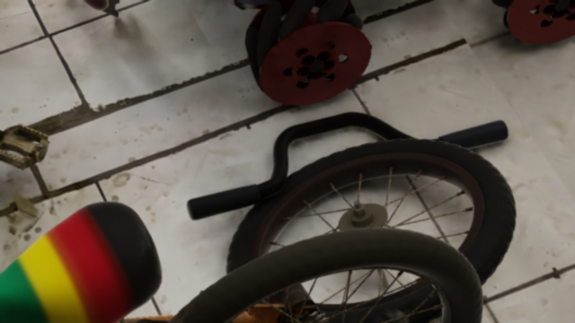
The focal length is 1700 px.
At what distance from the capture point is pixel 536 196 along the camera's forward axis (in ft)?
7.91

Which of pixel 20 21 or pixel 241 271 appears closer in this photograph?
pixel 241 271

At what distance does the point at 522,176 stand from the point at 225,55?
0.49m

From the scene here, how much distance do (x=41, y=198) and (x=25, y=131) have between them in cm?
10.7

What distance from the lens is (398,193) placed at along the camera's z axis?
2422 mm

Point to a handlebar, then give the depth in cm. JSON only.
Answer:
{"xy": [267, 187], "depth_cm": 236.0}

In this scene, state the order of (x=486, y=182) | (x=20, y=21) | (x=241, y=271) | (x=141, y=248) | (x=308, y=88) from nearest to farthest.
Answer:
1. (x=141, y=248)
2. (x=241, y=271)
3. (x=486, y=182)
4. (x=308, y=88)
5. (x=20, y=21)

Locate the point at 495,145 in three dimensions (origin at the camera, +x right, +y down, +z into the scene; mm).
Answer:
(302, -23, 2470)

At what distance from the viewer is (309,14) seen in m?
2.41

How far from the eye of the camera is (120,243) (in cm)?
170.7

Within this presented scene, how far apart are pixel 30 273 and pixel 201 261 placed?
2.208 feet

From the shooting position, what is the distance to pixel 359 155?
2.40 meters

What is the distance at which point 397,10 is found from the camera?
263.8cm

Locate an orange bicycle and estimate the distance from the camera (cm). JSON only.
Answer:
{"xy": [108, 275], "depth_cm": 169.1}

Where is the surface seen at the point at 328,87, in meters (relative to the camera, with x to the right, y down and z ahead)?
(0.060, -0.109, 2.490)

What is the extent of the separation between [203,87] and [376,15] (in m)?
0.30

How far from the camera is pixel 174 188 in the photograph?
243.9cm

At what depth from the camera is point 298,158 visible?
8.091 feet

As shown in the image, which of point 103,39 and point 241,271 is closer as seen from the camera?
point 241,271
